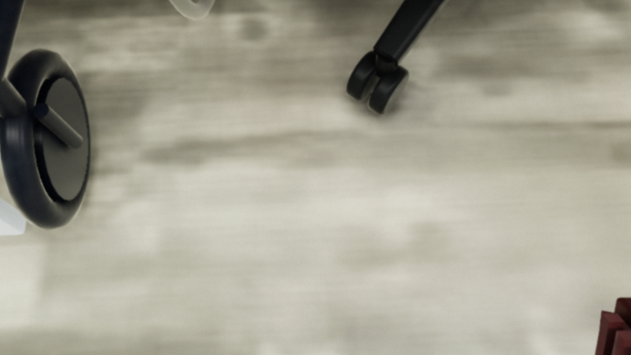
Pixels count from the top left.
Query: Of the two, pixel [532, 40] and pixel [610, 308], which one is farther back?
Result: Pixel [532, 40]
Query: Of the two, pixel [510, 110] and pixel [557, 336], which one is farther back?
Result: Pixel [510, 110]
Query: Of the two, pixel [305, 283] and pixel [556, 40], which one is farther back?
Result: Pixel [556, 40]
